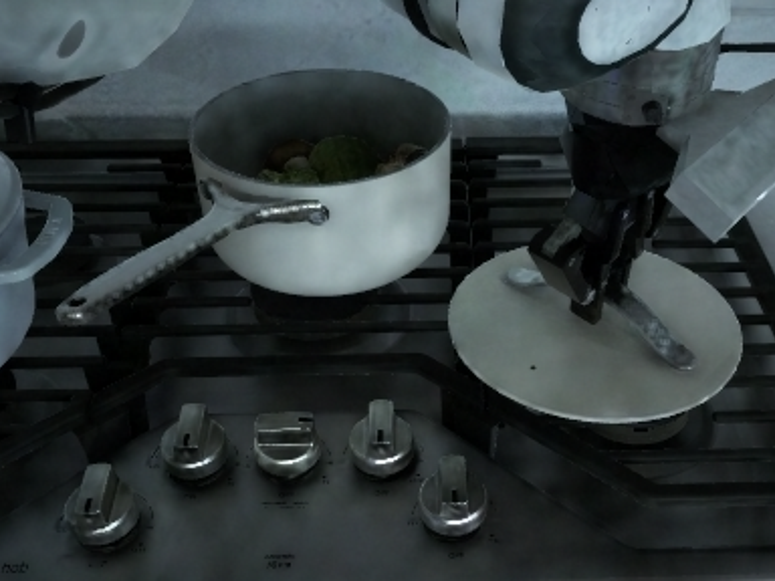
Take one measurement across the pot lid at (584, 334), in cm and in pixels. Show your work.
Physical span: about 19.8 cm
Edge pixels: (450, 330), (742, 340)
Span in pixels = sqrt((742 - 450)^2 + (340 - 330)^2) = 292 px
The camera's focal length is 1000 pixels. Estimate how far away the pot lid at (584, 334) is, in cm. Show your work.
Depth = focal length * physical span / span in pixels = 1000 * 19.8 / 292 = 67.8 cm
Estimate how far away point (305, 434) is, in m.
0.65
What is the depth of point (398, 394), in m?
0.79
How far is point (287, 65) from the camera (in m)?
0.99
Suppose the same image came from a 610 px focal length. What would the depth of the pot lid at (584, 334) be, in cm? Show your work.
Depth = focal length * physical span / span in pixels = 610 * 19.8 / 292 = 41.4 cm
